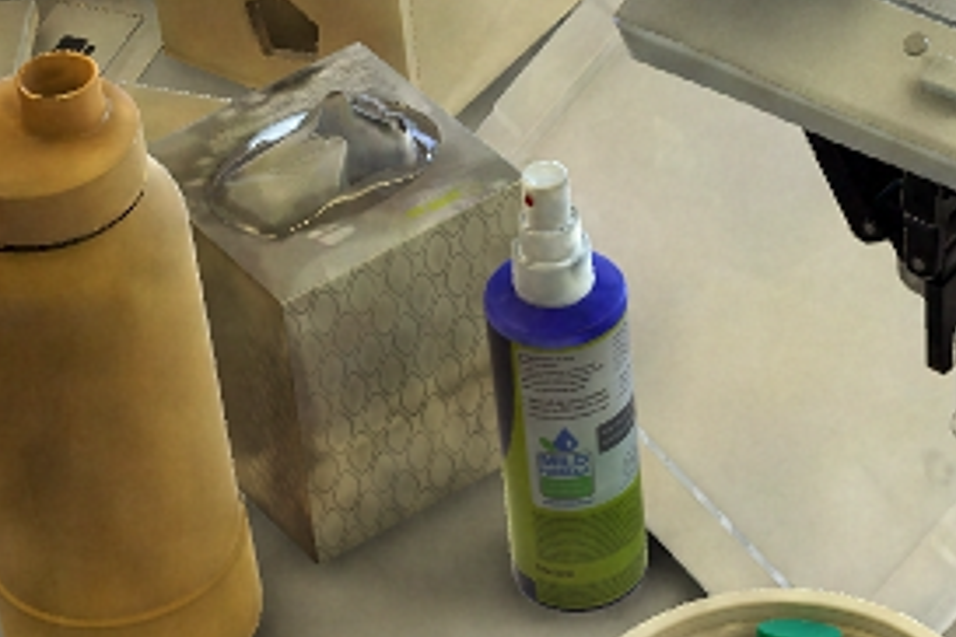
### How far should the jaws open to grab the spray bottle near 569,456 in centimeters? Return JSON.
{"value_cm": 5}

### Estimate the true distance between the spray bottle near 569,456 and the water bottle near 71,481. Answer in centimeters. Return JSON.
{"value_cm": 17}

### Give me the depth of the water bottle near 71,481. Answer in centimeters. Return JSON.
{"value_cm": 132}

